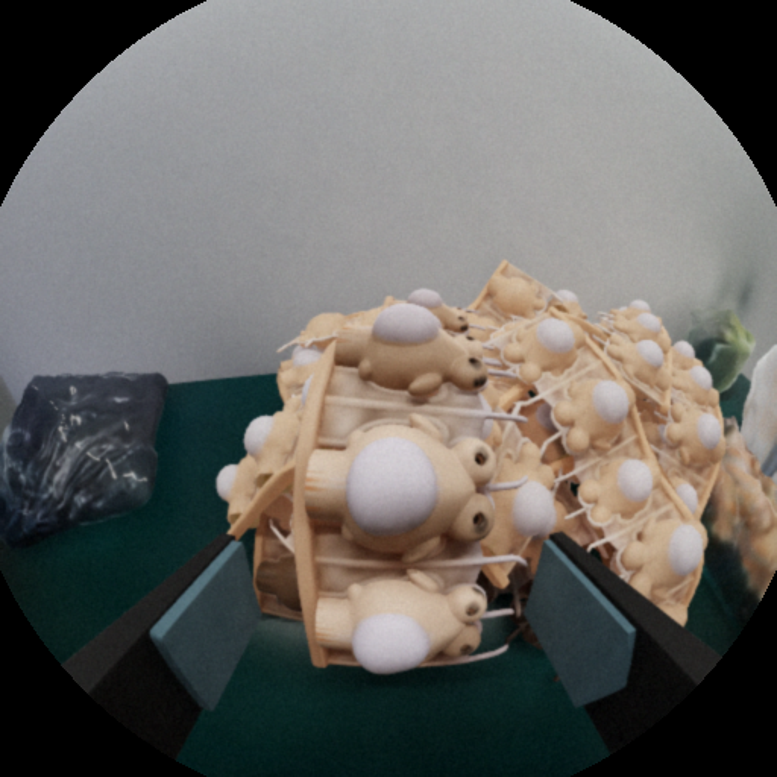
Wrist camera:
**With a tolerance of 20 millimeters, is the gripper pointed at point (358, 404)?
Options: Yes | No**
No

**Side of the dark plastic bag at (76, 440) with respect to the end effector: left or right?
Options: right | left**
left

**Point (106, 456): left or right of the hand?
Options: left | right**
left

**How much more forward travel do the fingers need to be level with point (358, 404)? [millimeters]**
15 millimeters

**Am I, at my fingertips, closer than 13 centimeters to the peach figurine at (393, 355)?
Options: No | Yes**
Yes

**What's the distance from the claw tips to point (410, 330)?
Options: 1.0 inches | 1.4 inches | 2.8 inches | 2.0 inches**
2.8 inches

